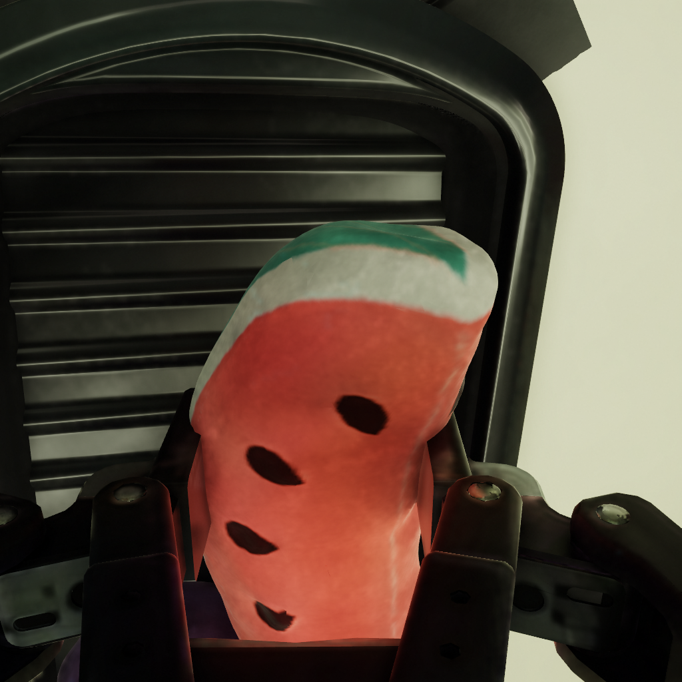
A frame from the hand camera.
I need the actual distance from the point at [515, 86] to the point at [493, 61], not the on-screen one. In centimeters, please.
0.8
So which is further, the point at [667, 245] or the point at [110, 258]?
point at [667, 245]
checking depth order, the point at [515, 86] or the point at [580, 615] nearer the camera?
point at [580, 615]
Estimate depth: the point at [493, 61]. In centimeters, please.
17.7
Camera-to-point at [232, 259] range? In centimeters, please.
20.7
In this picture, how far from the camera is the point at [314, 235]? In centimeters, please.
13.0
